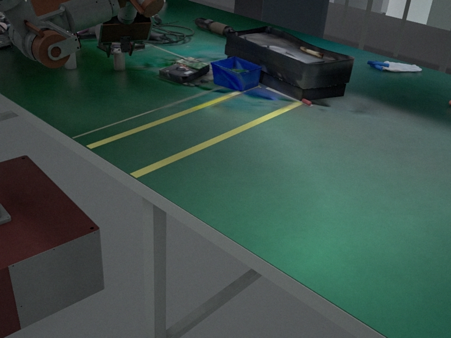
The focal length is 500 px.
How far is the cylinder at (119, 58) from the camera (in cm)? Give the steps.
Physical size ≈ 6.9 cm
Opposite edges: (119, 48), (119, 70)
Size in the image = 70 - 48 = 22 px
Distance = focal length × physical size / size in the image = 500 × 6.9 / 22 = 156.8 cm
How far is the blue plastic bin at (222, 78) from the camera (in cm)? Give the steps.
Physical size ≈ 15.1 cm
Opposite edges: (211, 66), (258, 80)
Size in the image = √((258 - 211)² + (80 - 66)²) = 49 px
Distance = focal length × physical size / size in the image = 500 × 15.1 / 49 = 154.1 cm
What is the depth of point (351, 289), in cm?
80.8
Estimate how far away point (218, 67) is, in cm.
149.7
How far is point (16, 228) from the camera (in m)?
1.550
